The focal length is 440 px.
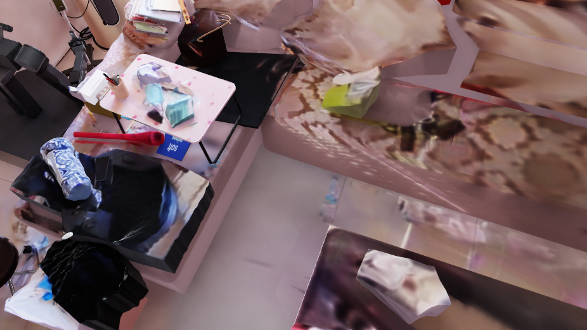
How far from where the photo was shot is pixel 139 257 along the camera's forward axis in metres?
1.935

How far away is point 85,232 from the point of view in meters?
1.963

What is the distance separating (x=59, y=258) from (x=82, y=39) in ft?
5.188

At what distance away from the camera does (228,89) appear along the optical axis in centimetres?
220.9

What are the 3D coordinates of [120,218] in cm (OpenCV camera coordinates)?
(-78.9, 24.6, 199.6)

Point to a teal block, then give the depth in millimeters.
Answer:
[177,113], 2116 millimeters

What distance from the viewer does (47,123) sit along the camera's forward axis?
2.723 metres

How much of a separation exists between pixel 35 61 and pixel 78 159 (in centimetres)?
66.1

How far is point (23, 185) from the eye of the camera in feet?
6.942

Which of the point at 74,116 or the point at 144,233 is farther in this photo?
the point at 74,116

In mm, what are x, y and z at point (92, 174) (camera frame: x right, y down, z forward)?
(-985, 47, 2149)

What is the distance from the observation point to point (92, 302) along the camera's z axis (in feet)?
6.044

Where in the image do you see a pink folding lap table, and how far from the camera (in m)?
(210, 89), 2.215 m

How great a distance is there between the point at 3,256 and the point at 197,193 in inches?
43.62

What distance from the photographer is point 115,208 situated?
79.35 inches

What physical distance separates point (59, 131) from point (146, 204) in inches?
41.60

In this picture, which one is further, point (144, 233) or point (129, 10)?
point (129, 10)

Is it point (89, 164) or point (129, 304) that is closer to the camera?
point (129, 304)

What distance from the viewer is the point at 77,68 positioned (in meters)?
2.776
